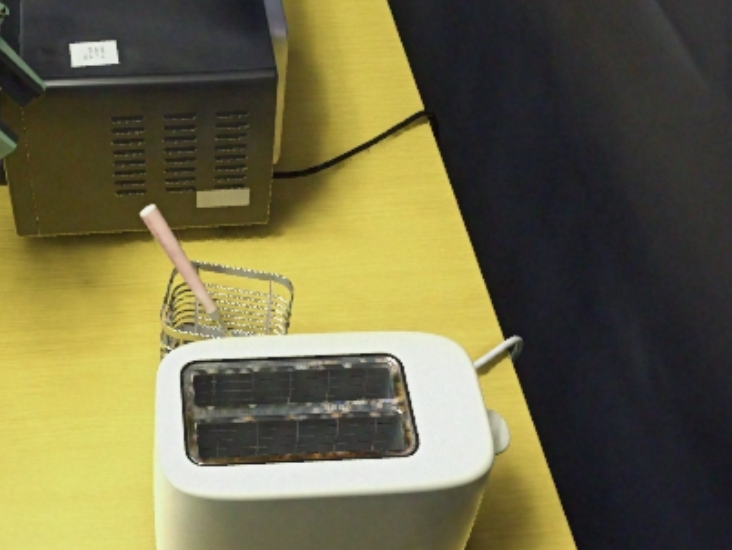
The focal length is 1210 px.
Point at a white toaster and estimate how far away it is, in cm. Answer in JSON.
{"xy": [366, 505], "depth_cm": 79.0}
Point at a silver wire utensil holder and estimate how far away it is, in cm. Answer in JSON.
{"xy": [244, 334], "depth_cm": 103.4}
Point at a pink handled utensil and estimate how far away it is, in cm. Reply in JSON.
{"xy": [201, 294], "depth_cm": 96.9}
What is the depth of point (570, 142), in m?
1.265
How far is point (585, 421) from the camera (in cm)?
137.2
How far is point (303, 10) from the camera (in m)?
1.368
